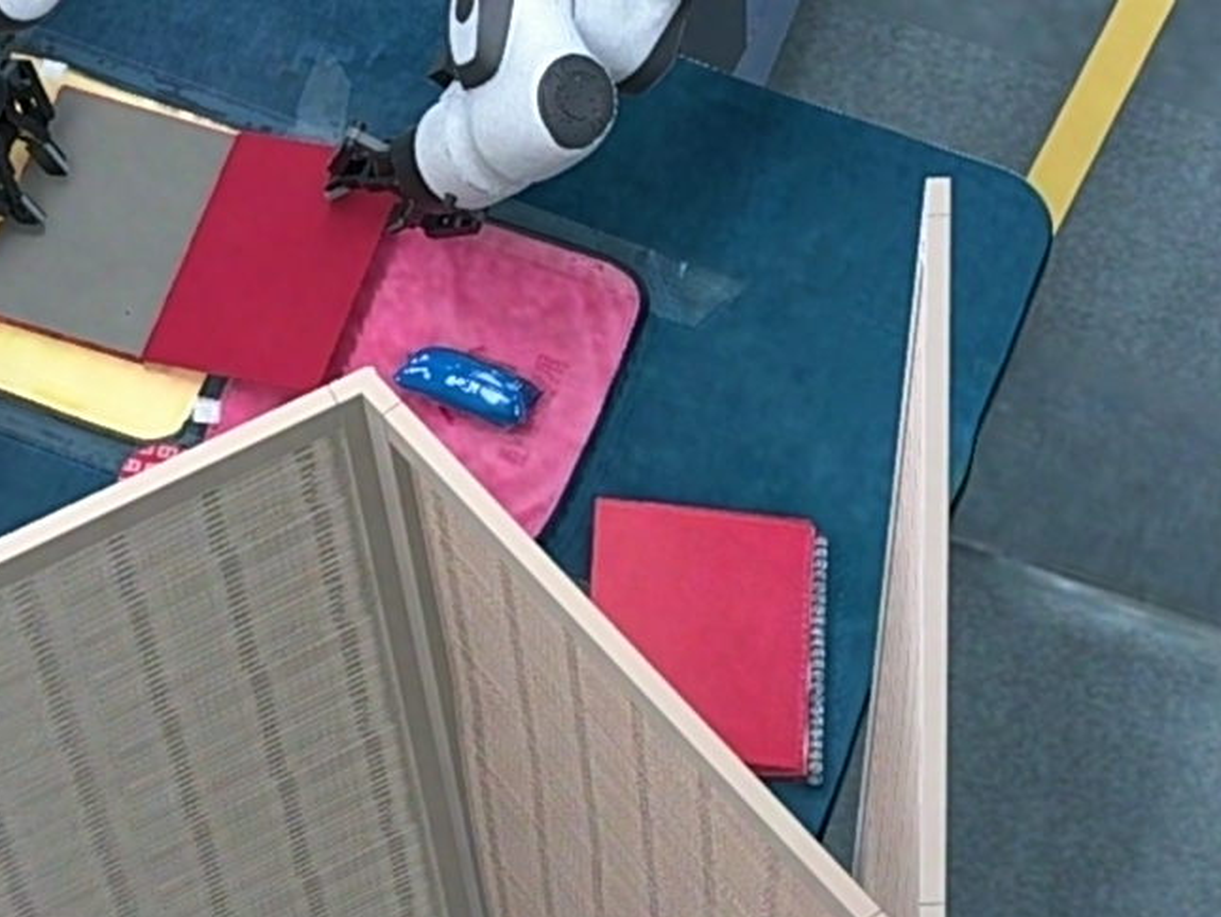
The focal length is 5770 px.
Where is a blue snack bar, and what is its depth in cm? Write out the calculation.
Location: (477, 390)
Endpoints: (406, 360), (528, 408)
Size in pixels = sqrt((528 - 406)^2 + (408 - 360)^2) = 131 px
Physical size ≈ 10.4 cm
Depth = focal length * physical size / size in pixels = 5770 * 10.4 / 131 = 458.1 cm
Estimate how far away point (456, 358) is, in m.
4.582
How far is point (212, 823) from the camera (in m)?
3.981
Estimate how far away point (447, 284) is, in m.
4.648
